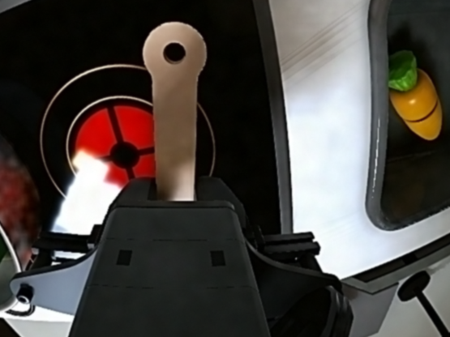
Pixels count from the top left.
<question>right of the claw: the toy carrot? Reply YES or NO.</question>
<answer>YES</answer>
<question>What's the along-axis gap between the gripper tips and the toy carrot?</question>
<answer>About 0.050 metres, forward only.</answer>
